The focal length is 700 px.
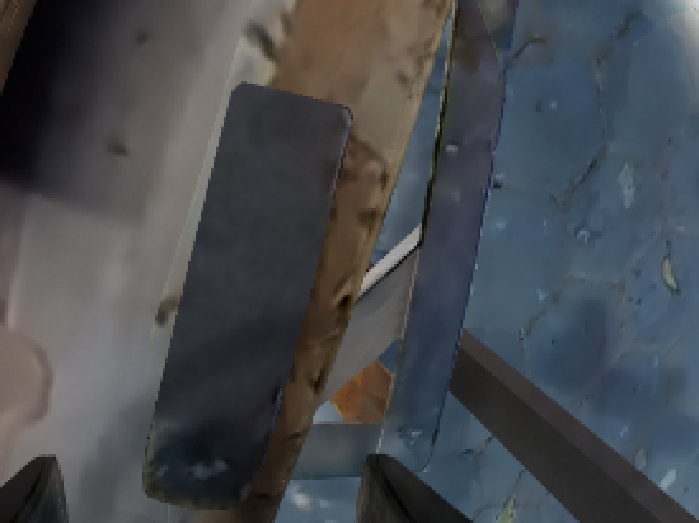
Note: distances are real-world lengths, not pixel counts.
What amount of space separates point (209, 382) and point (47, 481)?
0.168 feet

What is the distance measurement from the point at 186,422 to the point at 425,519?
67 millimetres

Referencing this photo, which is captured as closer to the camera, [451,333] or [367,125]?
[367,125]

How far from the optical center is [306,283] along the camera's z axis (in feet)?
0.43

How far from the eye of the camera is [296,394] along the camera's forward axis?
14.0 centimetres

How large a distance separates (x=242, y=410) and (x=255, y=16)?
7.4cm

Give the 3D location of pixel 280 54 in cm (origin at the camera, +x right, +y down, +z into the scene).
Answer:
(-1.1, -3.6, 11.8)

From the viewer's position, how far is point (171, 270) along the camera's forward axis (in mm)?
123

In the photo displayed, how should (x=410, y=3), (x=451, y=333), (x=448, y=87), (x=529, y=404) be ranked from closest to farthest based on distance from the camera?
1. (x=410, y=3)
2. (x=448, y=87)
3. (x=451, y=333)
4. (x=529, y=404)

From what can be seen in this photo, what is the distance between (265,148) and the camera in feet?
0.39

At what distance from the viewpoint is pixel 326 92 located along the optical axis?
0.12 m

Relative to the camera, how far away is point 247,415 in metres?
0.13

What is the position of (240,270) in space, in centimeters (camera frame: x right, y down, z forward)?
(-2.0, 0.2, 12.5)

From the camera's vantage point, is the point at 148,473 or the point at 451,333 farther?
the point at 451,333

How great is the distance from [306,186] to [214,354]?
35 mm

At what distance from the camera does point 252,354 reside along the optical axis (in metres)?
0.13

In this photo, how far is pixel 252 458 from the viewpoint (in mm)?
138
